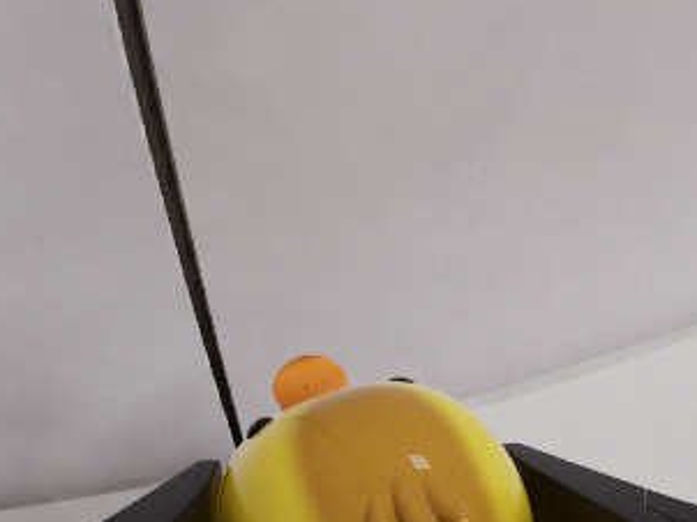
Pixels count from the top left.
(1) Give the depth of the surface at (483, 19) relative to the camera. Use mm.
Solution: 118 millimetres
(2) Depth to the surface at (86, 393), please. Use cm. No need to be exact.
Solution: 18 centimetres
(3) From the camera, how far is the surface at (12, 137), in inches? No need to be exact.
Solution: 4 inches
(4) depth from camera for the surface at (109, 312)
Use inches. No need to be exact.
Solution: 6 inches
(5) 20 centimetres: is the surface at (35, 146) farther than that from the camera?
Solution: nope
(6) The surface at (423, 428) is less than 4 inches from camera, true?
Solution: yep
